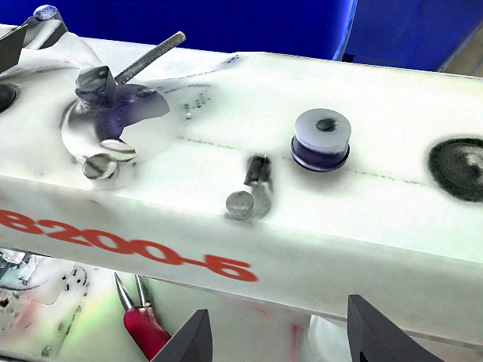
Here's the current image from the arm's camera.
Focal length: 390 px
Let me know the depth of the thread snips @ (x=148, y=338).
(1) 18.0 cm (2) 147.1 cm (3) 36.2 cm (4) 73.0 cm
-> 3
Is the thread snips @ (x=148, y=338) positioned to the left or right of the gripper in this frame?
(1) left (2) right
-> 1
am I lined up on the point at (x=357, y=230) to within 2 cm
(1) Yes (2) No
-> 2
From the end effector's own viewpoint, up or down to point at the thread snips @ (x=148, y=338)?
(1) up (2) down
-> 2
